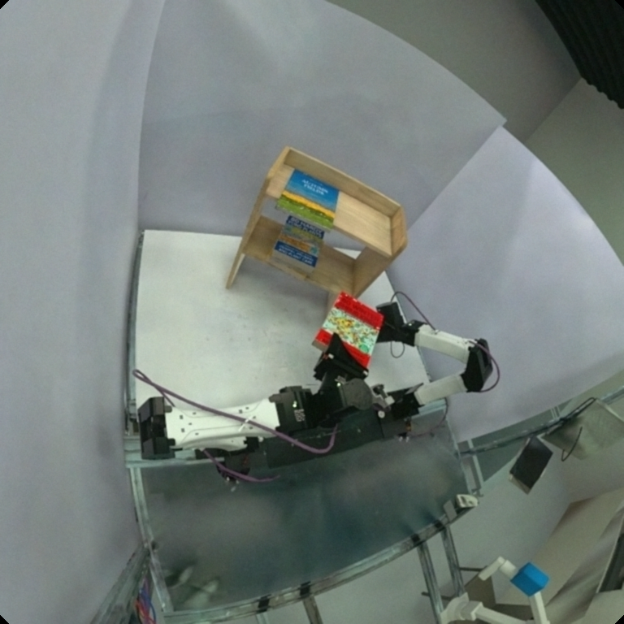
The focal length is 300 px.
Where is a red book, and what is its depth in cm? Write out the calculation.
Pixel: (347, 313)
Edge pixels: (326, 318), (374, 345)
Apparent size = sqrt((374 - 326)**2 + (345 - 318)**2) = 55 px
Real size ~ 13.0 cm
Depth = focal length * real size / apparent size = 300 * 13.0 / 55 = 70.9 cm
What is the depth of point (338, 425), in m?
0.921
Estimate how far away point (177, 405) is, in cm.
74.8
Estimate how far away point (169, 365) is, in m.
0.796
